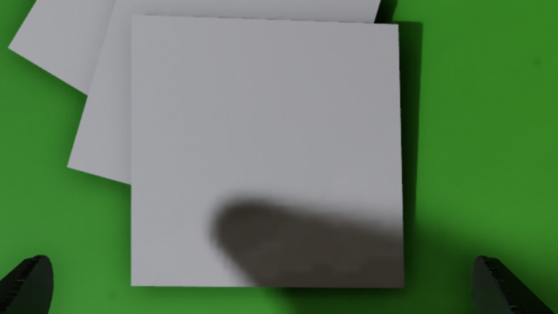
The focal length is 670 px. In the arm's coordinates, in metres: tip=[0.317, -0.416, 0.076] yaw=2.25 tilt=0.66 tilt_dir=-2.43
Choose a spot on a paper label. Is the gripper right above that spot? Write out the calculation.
Paper label: pixel (249, 174)
Spot straight below the gripper: (269, 256)
Error right in the image ≈ -0.004 m
Error up in the image ≈ 0.015 m
Image right, in the arm's axes = (cos(yaw), sin(yaw)) = (cos(2.25), sin(2.25)) = (-0.628, 0.778)
Image up, in the arm's axes = (-sin(yaw), cos(yaw)) = (-0.778, -0.628)
Move = error right × image right + error up × image up = -0.004 × (-0.628, 0.778) + 0.015 × (-0.778, -0.628) = (-0.009, -0.013) m
New position = tip + move = (0.317, -0.416) + (-0.009, -0.013) = (0.308, -0.429) m
Length of the move = √((-0.009)² + (-0.013)²) = 0.016 m
Lined up (within 0.02 m)? 0.016 < 0.02, so yes
